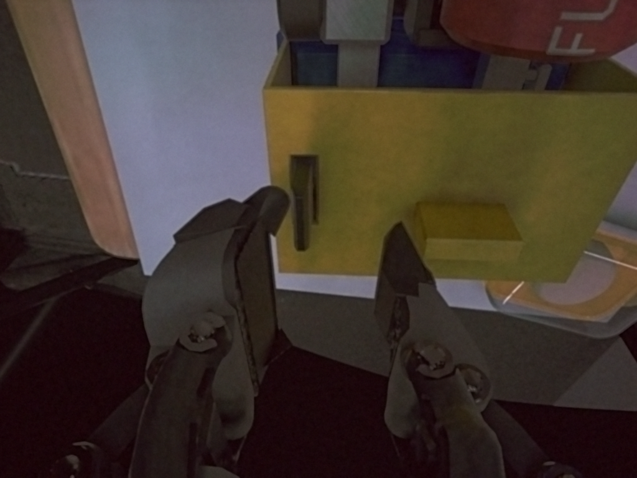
At what distance from the camera does the spot at pixel (349, 155) appear, in cm?
15.0 cm
Which is nearer to the camera, would you say: the spot at pixel (153, 192) or the spot at pixel (361, 60)?
The spot at pixel (361, 60)
Straight-line distance, the spot at pixel (186, 254) to the spot at pixel (361, 60), in cm?
11.6 cm
Which is further into the scene, the spot at pixel (186, 254) or the spot at pixel (536, 107)?
The spot at pixel (536, 107)
Depth to the spot at pixel (246, 284), please. Measure in cm.
9.6 cm
What's the range from the camera to the spot at pixel (576, 142), in cm?
14.2 cm
